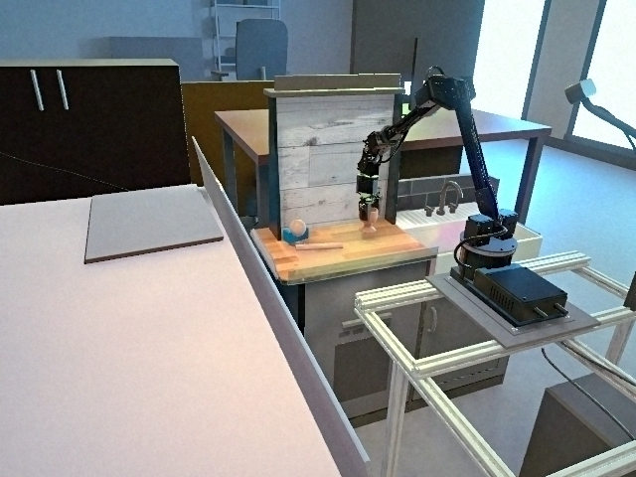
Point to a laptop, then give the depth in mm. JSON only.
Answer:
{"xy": [159, 231], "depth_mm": 763}

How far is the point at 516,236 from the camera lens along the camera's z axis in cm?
129.3

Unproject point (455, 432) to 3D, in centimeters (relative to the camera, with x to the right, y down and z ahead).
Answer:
(17.7, 25.0, 57.5)

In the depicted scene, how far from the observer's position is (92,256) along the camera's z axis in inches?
26.49

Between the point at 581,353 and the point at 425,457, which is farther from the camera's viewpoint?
the point at 425,457

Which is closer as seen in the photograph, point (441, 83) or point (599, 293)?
point (441, 83)

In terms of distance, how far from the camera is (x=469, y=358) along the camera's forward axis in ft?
2.164

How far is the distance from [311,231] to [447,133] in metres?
0.683

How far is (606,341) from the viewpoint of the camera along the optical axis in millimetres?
1667

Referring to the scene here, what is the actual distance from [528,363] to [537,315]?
0.986 meters

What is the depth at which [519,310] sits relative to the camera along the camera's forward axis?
687 millimetres

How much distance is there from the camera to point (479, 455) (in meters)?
0.528

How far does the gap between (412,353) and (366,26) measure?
124.4cm

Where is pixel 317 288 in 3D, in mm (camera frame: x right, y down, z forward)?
(-1, 116, 1027)

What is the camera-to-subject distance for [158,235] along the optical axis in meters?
0.748

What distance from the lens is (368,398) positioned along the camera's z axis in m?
1.245

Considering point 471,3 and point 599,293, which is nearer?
point 471,3

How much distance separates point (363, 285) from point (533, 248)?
1.640ft
